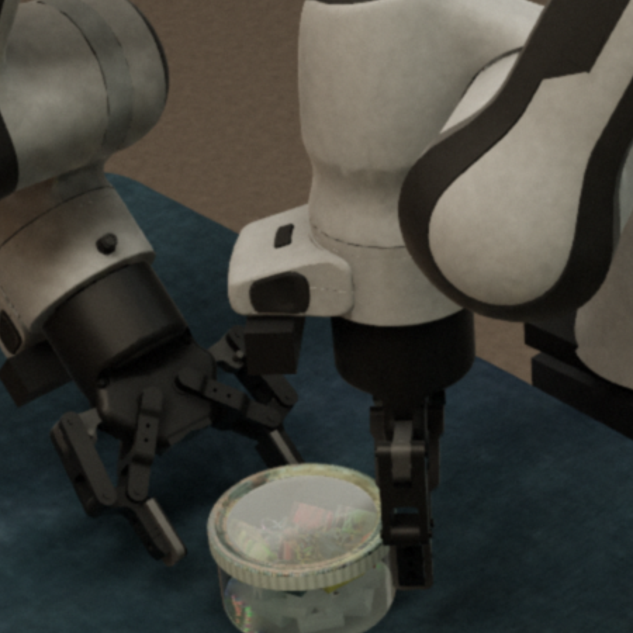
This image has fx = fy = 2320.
i need the depth for the clear round jar near (x=329, y=623)
[cm] -> 127 cm
depth of the point at (x=7, y=553)
[cm] -> 138 cm
Tell me how far it is between the point at (x=495, y=493) and the clear round jar near (x=329, y=623). [cm] -> 17 cm
Looking at this photo, what's the depth of the point at (x=495, y=493) (cm)? -> 139 cm
How far does the point at (x=134, y=393) lie from the point of view of this shot (cm)? -> 134 cm
Guess how far the point at (x=574, y=467) is from the lens. [cm] -> 141 cm
